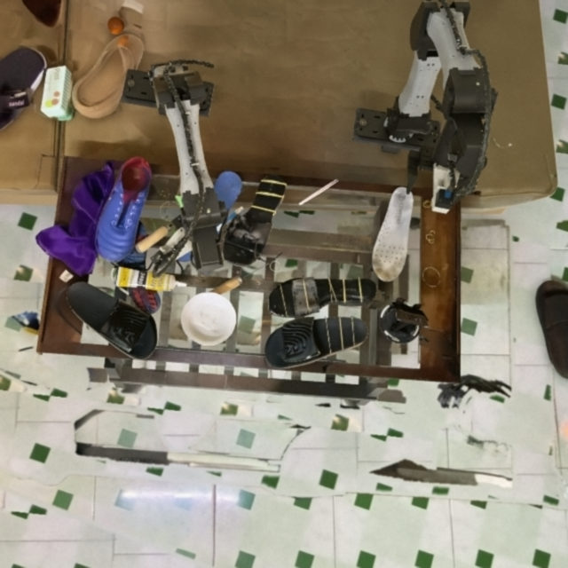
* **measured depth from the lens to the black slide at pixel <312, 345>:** 1.89 meters
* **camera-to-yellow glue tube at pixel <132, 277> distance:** 1.94 meters
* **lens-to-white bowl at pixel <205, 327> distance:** 1.95 meters
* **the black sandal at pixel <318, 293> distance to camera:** 1.98 meters
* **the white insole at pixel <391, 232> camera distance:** 2.05 meters
